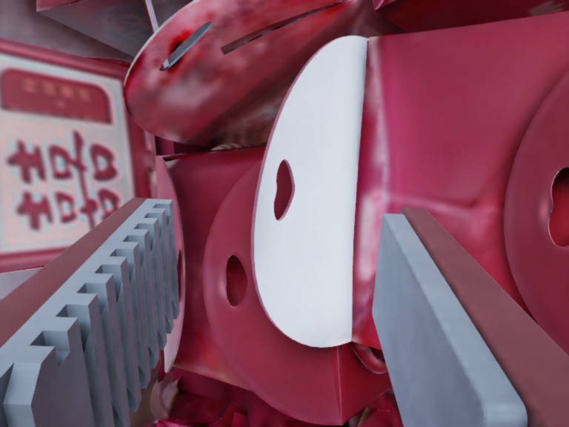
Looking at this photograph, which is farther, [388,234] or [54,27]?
[54,27]

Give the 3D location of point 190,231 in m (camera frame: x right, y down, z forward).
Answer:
(-0.038, 0.007, 0.183)

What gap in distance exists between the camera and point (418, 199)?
4.76 inches

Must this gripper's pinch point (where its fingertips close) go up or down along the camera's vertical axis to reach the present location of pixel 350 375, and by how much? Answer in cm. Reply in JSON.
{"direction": "down", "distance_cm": 4.4}

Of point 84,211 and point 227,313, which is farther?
point 84,211

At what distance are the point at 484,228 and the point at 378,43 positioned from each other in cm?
5.8

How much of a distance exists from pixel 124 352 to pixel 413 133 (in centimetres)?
9.5

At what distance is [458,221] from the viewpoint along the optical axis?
11.5 cm

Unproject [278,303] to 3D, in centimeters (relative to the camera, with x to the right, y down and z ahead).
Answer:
(-0.1, 2.2, 10.9)

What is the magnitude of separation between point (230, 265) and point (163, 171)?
0.047 metres

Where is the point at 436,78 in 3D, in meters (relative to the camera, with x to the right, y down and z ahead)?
(0.039, -0.035, 0.118)

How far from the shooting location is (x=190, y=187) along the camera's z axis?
0.603 ft

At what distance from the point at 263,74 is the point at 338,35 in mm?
28

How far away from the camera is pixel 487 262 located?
4.40 inches

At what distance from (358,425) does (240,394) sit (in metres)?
0.078

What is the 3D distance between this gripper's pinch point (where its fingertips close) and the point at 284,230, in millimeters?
35

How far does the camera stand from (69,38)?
0.974 ft

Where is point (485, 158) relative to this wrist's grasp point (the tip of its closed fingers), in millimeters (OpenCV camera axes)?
(51, -21, 38)

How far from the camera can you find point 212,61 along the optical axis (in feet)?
0.473

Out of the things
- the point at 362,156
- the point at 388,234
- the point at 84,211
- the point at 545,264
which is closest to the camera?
the point at 388,234

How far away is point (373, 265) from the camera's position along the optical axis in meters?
0.129

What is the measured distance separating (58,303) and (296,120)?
7.5cm

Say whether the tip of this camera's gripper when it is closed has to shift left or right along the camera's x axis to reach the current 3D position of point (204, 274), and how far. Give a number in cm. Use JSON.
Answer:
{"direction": "left", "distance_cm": 2.5}

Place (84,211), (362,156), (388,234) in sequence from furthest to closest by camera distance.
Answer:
1. (84,211)
2. (362,156)
3. (388,234)

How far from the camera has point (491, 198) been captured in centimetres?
11.1

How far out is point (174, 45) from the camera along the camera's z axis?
0.429 feet
